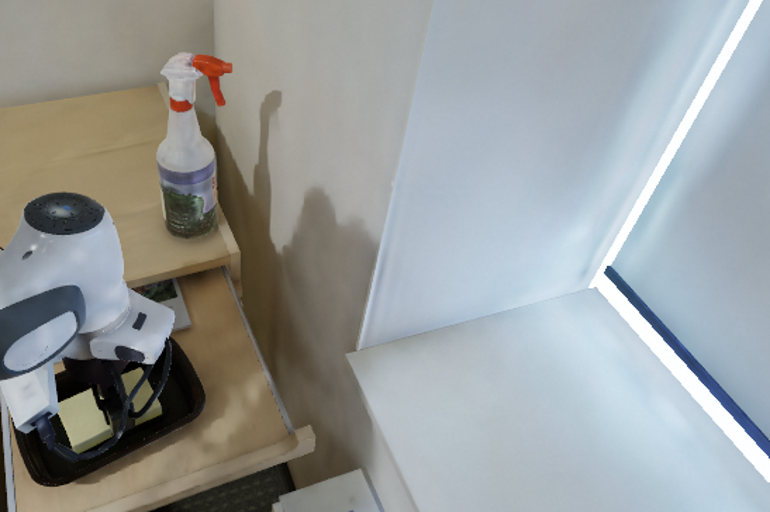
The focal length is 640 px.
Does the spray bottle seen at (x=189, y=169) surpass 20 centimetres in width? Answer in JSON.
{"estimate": false}

